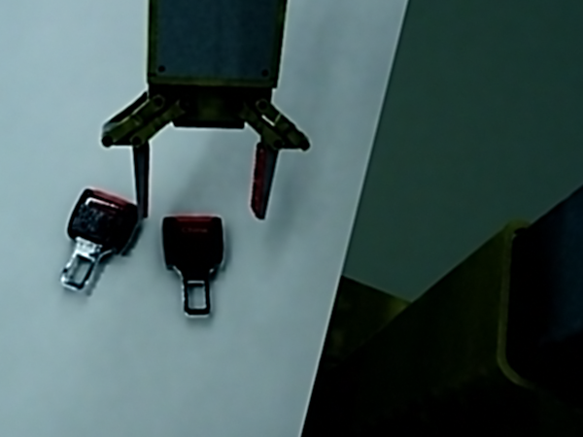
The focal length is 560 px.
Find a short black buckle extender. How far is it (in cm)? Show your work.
Position in the image: (190, 233)
Endpoints: (192, 214), (192, 316)
Size in pixels = 316 - 214 = 102 px
Actual size ~ 8.4 cm
Depth = focal length * actual size / size in pixels = 560 * 8.4 / 102 = 46.1 cm
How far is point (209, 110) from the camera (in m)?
0.40
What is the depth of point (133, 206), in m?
0.47
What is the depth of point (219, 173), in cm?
53.6
